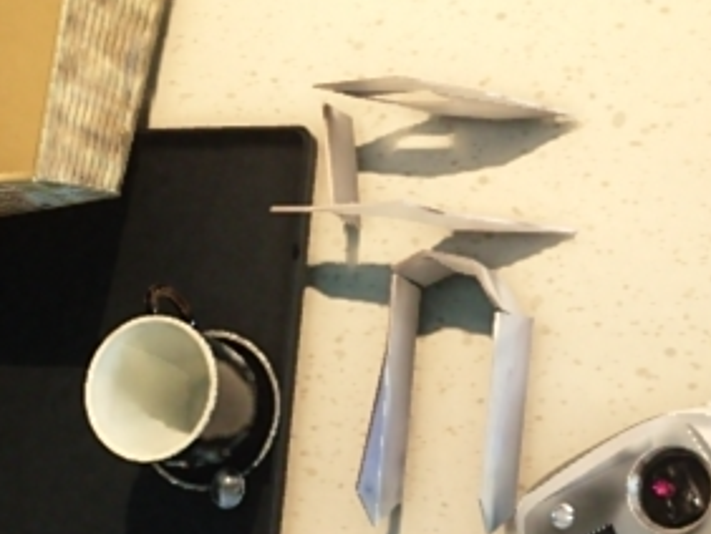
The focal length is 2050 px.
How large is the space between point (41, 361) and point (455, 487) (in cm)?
30.5

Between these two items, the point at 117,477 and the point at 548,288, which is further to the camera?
the point at 117,477

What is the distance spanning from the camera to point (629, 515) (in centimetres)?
112.9

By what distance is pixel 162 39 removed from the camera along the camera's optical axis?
54.31 inches

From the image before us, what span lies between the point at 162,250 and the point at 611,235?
0.983 ft

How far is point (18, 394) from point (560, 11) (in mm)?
435

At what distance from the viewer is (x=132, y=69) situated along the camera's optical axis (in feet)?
4.398

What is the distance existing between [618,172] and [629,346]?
0.106 metres

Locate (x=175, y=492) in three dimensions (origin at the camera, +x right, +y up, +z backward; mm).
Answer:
(-115, -144, -1300)

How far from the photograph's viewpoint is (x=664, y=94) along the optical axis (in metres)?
1.234

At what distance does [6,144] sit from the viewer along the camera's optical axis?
138.4cm

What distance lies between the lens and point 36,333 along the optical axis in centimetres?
136.5

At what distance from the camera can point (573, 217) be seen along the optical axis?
48.81 inches

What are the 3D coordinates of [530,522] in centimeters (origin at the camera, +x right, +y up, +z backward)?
(9.9, -14.5, -116.5)

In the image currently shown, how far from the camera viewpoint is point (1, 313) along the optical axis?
1.379 meters
